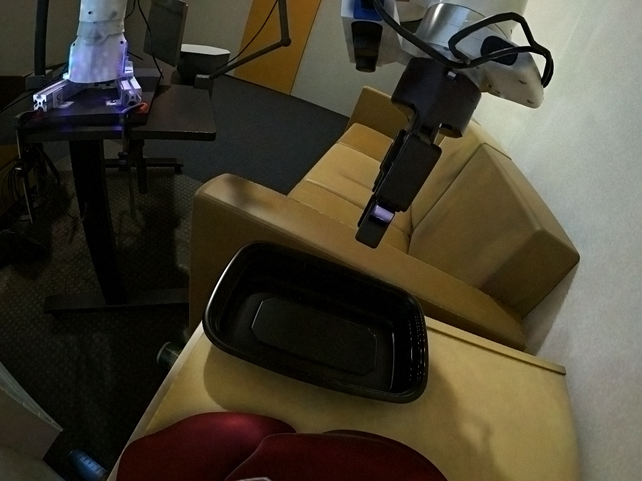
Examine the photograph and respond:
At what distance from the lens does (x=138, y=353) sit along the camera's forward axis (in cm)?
86.7

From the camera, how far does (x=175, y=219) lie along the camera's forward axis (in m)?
1.408

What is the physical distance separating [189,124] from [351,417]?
617 millimetres

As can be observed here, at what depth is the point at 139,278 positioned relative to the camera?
3.574 ft

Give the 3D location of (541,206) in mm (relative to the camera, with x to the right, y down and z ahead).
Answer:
(513, -79, 583)

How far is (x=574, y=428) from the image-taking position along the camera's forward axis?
0.962 ft

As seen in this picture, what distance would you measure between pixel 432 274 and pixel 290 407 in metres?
0.381

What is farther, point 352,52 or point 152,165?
point 152,165

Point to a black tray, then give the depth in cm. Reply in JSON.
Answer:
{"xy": [363, 324], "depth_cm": 34.9}

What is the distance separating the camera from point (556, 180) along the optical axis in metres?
0.622

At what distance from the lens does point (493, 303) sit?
21.15 inches

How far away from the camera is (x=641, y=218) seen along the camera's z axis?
0.316 meters

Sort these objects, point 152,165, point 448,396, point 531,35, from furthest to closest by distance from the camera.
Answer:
1. point 152,165
2. point 448,396
3. point 531,35

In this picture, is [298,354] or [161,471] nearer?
[161,471]

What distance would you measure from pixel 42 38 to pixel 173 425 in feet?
3.366

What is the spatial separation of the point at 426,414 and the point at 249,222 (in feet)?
1.263

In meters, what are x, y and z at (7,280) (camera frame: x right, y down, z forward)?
(-1.312, 0.169, 0.792)

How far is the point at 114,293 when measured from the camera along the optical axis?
33.47 inches
